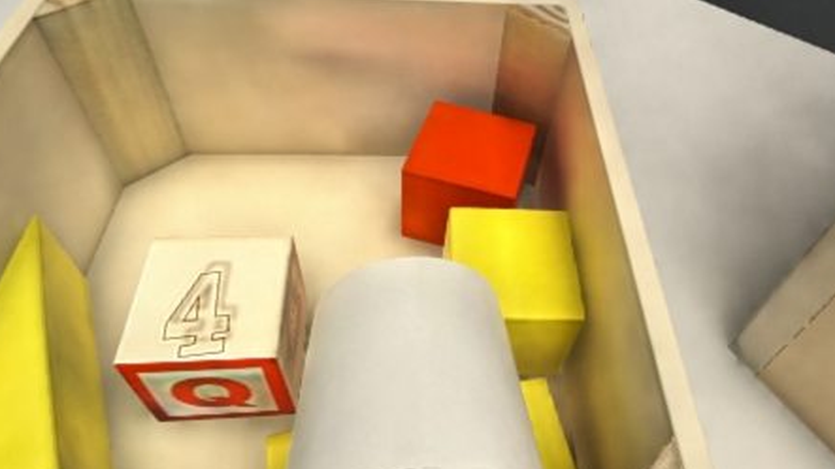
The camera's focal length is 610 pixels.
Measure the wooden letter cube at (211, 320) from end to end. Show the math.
True size ≈ 4.1 cm
Edges: (211, 235), (211, 419)
Size in pixels = 419 − 235 = 184 px
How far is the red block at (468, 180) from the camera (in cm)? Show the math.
True size ≈ 3.1 cm
Edges: (403, 164), (521, 193)
Size in pixels = √((521 − 403)² + (193 − 164)²) = 122 px
Depth = focal length × true size ÷ size in pixels = 610 × 3.1 ÷ 122 = 15.5 cm
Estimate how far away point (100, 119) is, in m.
0.161
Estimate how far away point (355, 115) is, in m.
0.183
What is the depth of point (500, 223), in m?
0.146
